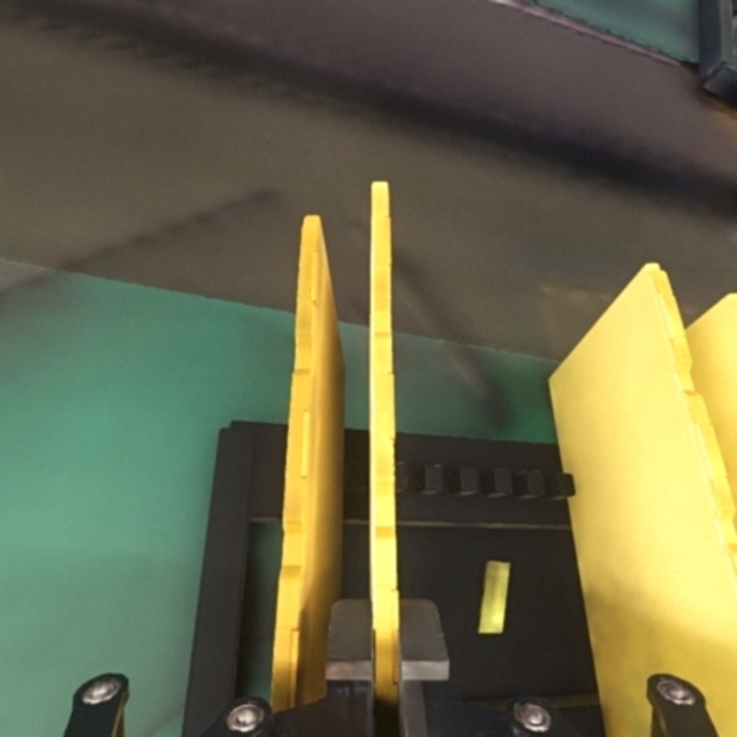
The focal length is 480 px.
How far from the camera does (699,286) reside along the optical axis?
36.3 cm

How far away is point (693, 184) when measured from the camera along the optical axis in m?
0.413

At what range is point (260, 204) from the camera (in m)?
0.286

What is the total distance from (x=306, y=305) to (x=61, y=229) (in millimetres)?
199

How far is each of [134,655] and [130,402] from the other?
0.341 ft

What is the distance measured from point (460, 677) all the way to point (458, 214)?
26.6 cm

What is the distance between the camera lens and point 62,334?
226 millimetres

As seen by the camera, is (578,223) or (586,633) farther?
(578,223)

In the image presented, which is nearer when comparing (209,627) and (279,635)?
(279,635)

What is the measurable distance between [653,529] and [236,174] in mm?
276

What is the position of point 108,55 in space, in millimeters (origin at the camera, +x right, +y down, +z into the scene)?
(-161, -194, 299)

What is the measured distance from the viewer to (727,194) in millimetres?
421

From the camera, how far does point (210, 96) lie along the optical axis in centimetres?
30.8

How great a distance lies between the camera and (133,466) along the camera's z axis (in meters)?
0.213

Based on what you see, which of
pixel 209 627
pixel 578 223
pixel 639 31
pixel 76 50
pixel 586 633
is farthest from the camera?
pixel 639 31

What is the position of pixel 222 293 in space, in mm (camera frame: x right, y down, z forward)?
(-78, -40, 257)

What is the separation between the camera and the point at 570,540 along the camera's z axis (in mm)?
250
